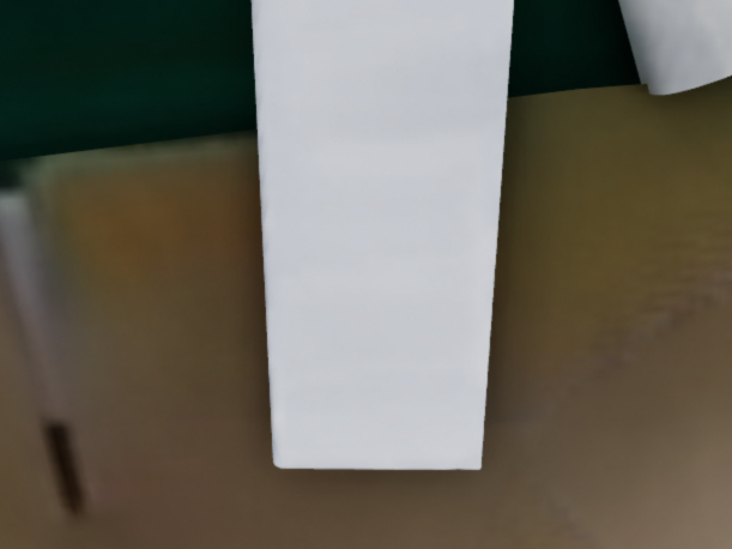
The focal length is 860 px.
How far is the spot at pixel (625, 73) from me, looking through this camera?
191mm

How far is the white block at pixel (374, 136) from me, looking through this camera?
157mm

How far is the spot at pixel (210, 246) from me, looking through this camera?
184mm

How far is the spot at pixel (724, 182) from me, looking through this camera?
180mm

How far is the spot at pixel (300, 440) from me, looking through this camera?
179mm

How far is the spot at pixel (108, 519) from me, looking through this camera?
209mm

